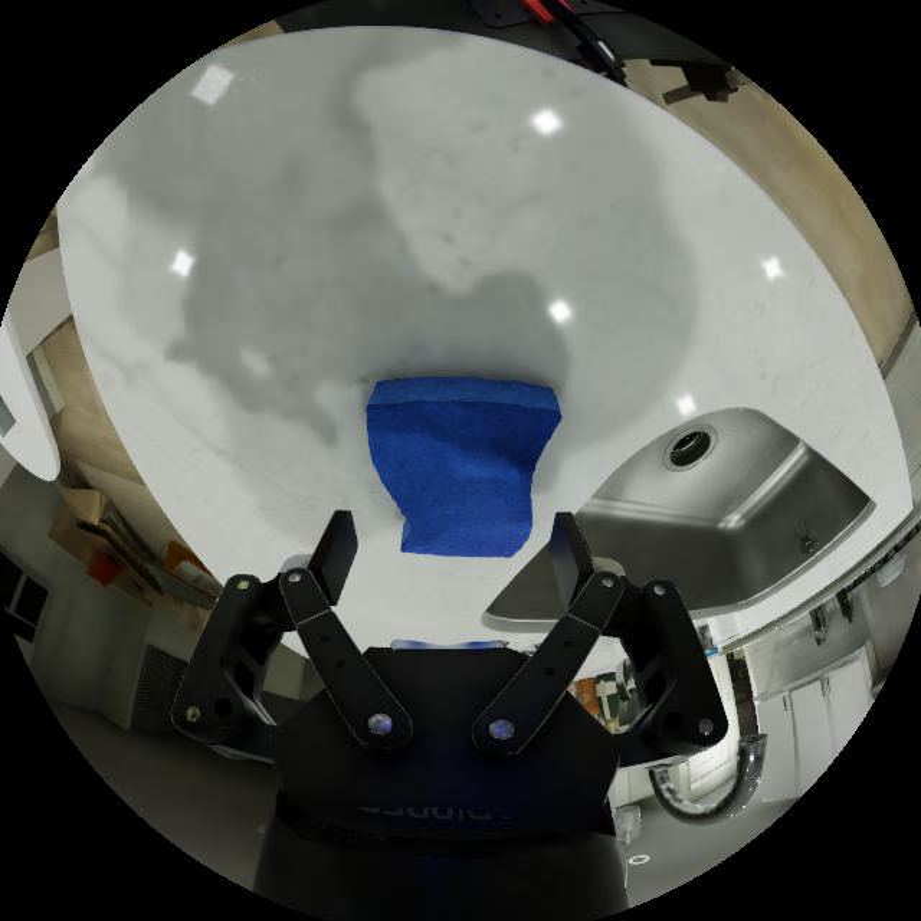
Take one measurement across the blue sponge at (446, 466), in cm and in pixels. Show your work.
Actual size ≈ 6.9 cm
Opposite edges: (372, 464), (535, 469)
Apparent size = sqrt((535 - 372)^2 + (469 - 464)^2) = 163 px
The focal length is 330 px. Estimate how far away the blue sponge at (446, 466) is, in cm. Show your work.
Depth = focal length * actual size / apparent size = 330 * 6.9 / 163 = 14.0 cm
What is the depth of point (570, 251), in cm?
9.5
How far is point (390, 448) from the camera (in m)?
0.13
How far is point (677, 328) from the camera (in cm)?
11.1
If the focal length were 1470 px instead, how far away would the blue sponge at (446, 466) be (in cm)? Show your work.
Depth = focal length * actual size / apparent size = 1470 * 6.9 / 163 = 62.2 cm
